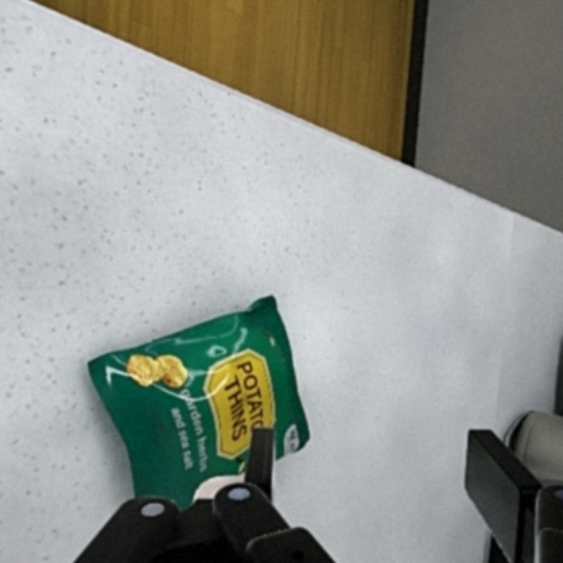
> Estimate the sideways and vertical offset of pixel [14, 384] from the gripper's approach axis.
Left 17.8 centimetres, down 1.7 centimetres.
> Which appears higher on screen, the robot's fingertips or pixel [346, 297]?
Pixel [346, 297].
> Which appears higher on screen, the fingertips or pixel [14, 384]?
Pixel [14, 384].
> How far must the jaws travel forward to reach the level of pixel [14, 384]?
About 11.6 centimetres.
